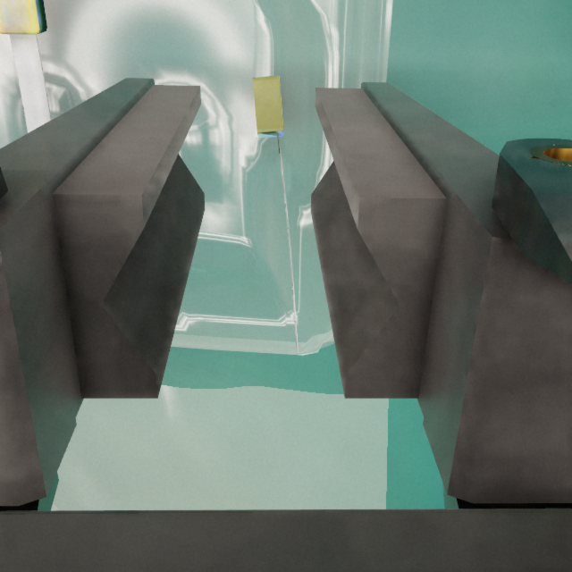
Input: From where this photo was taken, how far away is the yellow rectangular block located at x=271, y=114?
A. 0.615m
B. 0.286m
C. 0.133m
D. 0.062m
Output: C
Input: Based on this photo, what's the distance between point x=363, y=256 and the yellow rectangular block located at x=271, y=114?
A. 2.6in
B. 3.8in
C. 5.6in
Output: A
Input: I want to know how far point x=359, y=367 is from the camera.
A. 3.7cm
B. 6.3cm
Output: B
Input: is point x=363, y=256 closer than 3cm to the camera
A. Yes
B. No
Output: B
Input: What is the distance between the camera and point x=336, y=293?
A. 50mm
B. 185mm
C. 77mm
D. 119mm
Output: C
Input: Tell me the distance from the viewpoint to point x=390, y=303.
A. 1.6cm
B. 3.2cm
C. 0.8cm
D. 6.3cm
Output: D
